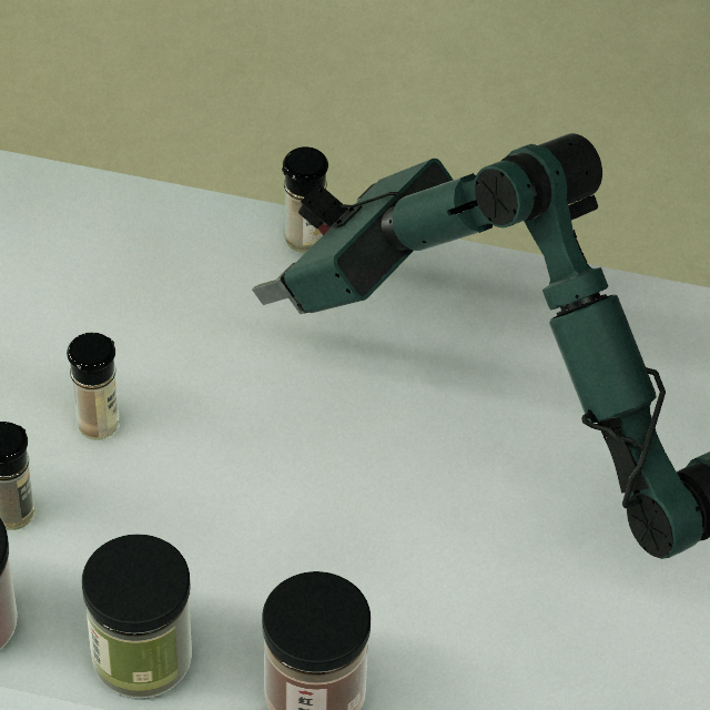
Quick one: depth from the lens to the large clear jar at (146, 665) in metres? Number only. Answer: 2.05
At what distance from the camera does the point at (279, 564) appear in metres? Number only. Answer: 2.18
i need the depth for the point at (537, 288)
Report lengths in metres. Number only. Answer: 2.38
